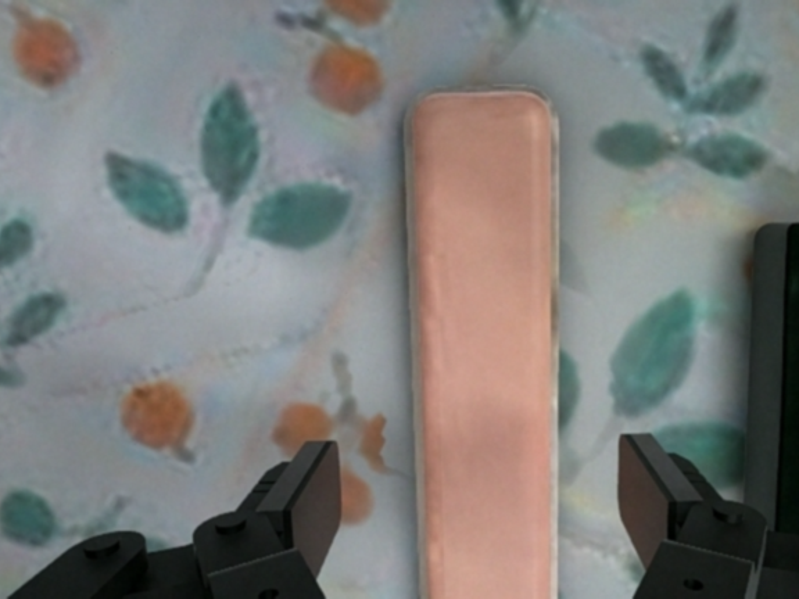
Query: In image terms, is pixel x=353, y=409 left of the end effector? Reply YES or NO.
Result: YES
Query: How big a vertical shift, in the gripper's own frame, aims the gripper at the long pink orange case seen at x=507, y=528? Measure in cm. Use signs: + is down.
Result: 4.1
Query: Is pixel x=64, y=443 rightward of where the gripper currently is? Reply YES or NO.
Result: NO
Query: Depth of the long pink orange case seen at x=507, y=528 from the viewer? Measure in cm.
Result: 20.4
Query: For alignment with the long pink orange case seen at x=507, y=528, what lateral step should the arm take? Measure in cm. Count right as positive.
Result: 1.0
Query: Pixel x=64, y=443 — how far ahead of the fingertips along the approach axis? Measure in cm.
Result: 7.1
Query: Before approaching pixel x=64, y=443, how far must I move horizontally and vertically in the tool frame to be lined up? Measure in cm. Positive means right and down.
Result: -15.0, 2.0
